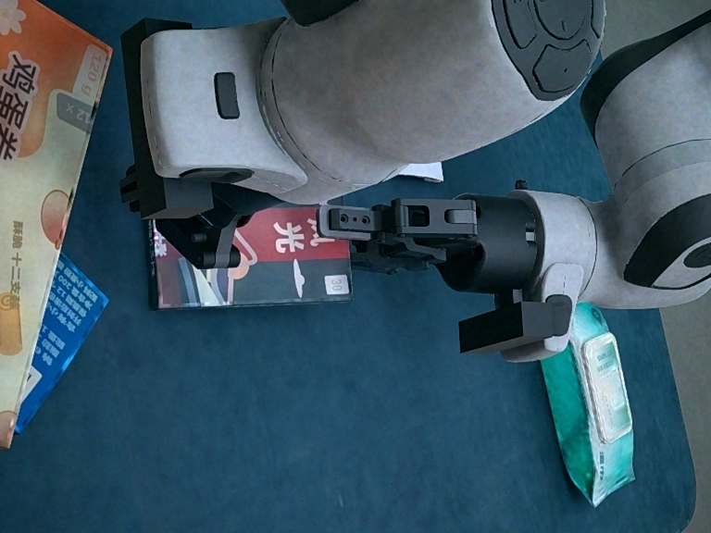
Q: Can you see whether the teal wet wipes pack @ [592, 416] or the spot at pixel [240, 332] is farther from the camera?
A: The teal wet wipes pack @ [592, 416].
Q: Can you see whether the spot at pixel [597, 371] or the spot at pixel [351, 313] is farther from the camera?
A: The spot at pixel [597, 371].
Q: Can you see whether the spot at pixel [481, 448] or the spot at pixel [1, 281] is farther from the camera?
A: The spot at pixel [481, 448].
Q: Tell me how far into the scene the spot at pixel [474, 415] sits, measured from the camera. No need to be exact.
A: About 96 centimeters.
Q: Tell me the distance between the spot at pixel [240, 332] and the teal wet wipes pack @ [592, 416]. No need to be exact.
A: About 43 centimeters.
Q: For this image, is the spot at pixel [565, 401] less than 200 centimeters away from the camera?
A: Yes.
